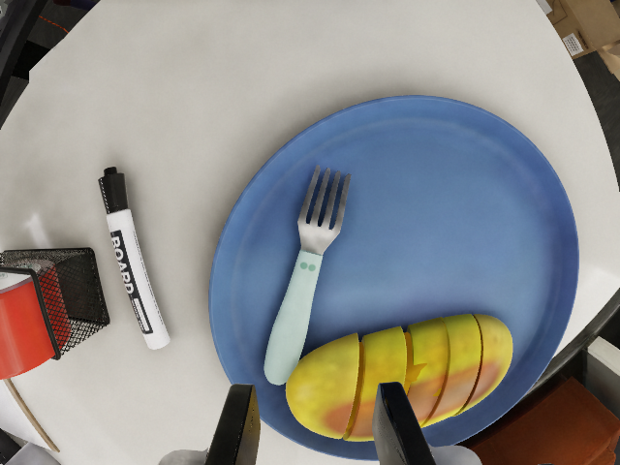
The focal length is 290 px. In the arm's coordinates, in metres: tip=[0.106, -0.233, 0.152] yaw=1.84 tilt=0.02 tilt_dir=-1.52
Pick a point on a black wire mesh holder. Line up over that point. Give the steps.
Black wire mesh holder: pixel (38, 292)
Spot straight below the gripper: (316, 299)
Error right in the image ~ -0.157 m
Error up in the image ~ 0.013 m
Image right, in the arm's axes = (cos(yaw), sin(yaw)) = (cos(1.84), sin(1.84)) = (-0.266, 0.964)
Image up, in the arm's axes = (-sin(yaw), cos(yaw)) = (-0.964, -0.266)
Move = error right * image right + error up * image up = -0.157 * (-0.266, 0.964) + 0.013 * (-0.964, -0.266) = (0.029, -0.155) m
New position = tip + move = (0.106, -0.233) + (0.029, -0.155) = (0.135, -0.388) m
Length of the move = sqrt(0.029**2 + (-0.155)**2) = 0.158 m
Lined up already (within 0.02 m)? 0.158 >= 0.02, so no
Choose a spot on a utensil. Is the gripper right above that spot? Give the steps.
Utensil: pixel (283, 352)
Spot straight below the gripper: (316, 299)
Error right in the image ~ -0.020 m
Error up in the image ~ -0.031 m
Image right, in the arm's axes = (cos(yaw), sin(yaw)) = (cos(1.84), sin(1.84)) = (-0.266, 0.964)
Image up, in the arm's axes = (-sin(yaw), cos(yaw)) = (-0.964, -0.266)
Move = error right * image right + error up * image up = -0.020 * (-0.266, 0.964) + (-0.031) * (-0.964, -0.266) = (0.035, -0.011) m
New position = tip + move = (0.106, -0.233) + (0.035, -0.011) = (0.141, -0.244) m
Length of the move = sqrt(0.035**2 + (-0.011)**2) = 0.037 m
Lined up (within 0.02 m)? 0.037 >= 0.02, so no
